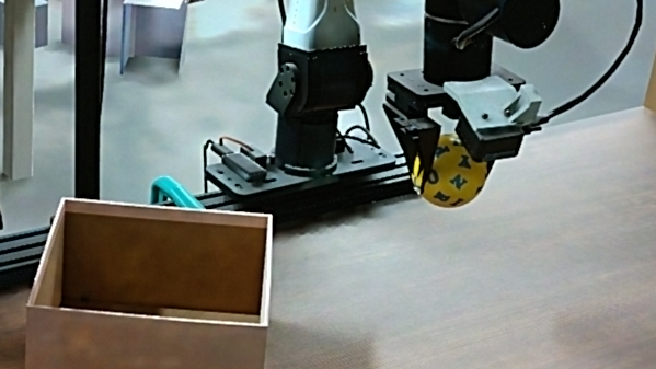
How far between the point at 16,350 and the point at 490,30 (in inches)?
18.72

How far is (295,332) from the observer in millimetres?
1316

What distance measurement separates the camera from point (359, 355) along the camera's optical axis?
129.4 centimetres

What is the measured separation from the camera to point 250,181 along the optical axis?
57.44 inches

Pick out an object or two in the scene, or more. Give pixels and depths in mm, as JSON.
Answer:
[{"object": "open box container", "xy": [147, 322], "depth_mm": 1120}]

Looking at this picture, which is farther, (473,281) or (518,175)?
(518,175)

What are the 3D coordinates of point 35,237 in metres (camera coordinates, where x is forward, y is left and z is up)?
(1.382, 0.274, -0.049)

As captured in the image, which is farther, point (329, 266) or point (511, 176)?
point (511, 176)

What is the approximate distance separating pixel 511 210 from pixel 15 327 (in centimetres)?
56.2

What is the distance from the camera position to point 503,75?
1.27 meters

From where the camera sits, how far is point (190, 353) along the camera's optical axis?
1.13 metres

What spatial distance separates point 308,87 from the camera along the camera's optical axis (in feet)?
4.65

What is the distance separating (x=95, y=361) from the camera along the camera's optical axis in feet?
3.73

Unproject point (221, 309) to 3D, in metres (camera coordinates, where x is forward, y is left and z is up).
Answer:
(1.325, 0.095, -0.112)

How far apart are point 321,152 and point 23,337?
376 mm

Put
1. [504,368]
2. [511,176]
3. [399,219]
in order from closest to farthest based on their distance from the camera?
[504,368] < [399,219] < [511,176]

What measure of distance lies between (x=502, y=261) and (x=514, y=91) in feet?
0.99

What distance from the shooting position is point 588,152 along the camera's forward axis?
1734 mm
